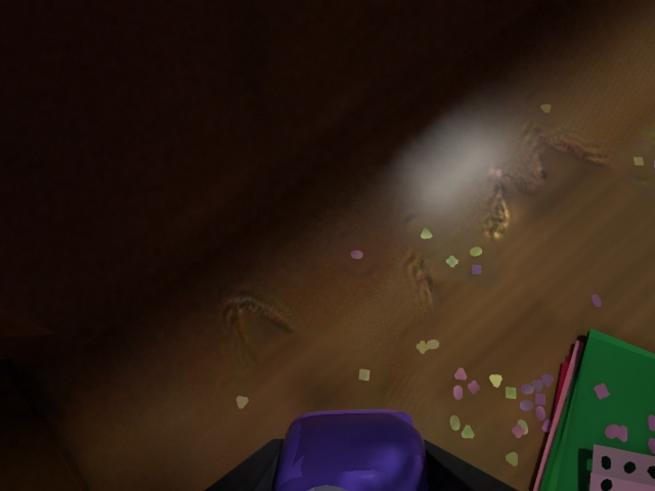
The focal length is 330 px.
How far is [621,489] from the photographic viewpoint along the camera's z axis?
0.431 ft

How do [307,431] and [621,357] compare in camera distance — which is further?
[621,357]

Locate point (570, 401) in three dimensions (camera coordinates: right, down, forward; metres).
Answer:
(0.106, 0.068, 0.144)

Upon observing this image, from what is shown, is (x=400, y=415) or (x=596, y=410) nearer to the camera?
(x=400, y=415)

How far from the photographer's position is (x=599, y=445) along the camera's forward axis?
0.435ft

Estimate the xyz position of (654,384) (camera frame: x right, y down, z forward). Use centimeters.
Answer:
(14.2, 6.0, 14.3)

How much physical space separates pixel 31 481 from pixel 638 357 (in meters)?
0.248

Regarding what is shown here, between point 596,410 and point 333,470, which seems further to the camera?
point 596,410

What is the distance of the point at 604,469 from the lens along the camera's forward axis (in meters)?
0.132

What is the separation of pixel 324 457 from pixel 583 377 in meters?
0.141

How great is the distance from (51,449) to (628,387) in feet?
0.799

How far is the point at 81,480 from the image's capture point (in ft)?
0.446

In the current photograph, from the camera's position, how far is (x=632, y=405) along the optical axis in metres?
0.141

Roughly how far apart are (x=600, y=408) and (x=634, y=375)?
21 mm

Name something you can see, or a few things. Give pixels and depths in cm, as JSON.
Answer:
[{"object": "pink punched paper", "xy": [640, 473], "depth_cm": 13.2}, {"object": "pale pink sheet", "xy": [543, 466], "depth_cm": 14.0}]

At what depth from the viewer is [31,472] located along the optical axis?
0.122 meters

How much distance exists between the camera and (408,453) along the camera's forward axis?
0.198 ft

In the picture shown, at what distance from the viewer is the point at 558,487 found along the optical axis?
0.135 m
